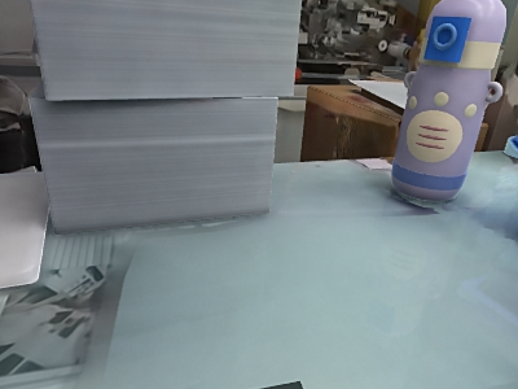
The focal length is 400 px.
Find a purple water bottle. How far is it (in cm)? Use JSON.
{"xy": [433, 106], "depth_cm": 36.6}
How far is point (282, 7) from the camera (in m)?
0.289
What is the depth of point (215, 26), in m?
0.275
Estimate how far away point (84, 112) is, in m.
0.273
